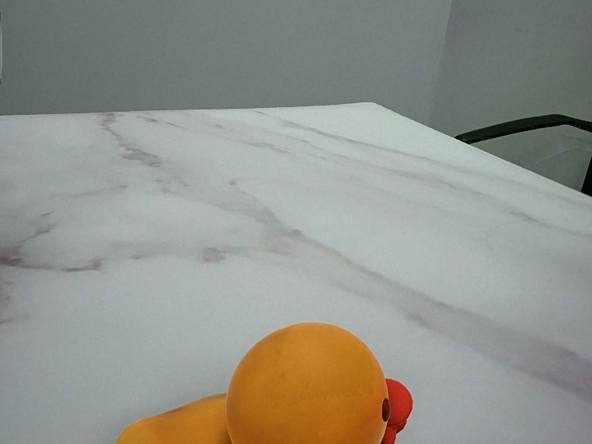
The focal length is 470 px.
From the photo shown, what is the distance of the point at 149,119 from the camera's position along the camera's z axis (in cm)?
53.1

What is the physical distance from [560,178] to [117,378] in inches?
52.38

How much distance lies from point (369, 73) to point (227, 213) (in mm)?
1334

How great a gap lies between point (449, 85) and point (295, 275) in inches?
59.49

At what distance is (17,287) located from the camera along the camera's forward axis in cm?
23.6

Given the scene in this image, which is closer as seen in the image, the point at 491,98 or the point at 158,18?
the point at 158,18

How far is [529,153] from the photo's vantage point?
4.376 ft

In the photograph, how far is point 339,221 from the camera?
329mm

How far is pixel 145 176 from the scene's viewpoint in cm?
37.9

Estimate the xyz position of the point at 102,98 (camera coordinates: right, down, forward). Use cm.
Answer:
(-51.5, -33.0, 126.1)

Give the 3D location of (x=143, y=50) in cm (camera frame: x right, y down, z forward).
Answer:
(-40.2, -45.3, 124.9)

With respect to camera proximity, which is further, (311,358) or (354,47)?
(354,47)

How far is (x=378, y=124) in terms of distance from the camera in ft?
1.905

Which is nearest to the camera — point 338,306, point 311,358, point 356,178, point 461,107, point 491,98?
point 311,358

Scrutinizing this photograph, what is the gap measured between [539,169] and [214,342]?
132.6 cm

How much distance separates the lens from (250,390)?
106 mm

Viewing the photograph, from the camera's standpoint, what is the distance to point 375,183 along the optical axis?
39.9 cm

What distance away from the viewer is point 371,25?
146.8 cm

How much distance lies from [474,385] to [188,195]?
0.770 feet

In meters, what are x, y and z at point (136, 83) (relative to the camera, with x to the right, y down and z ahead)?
(-0.432, -0.374, 1.277)

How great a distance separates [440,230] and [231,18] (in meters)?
1.159

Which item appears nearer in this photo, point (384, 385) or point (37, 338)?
point (384, 385)

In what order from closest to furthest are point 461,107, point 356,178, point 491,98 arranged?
point 356,178, point 491,98, point 461,107
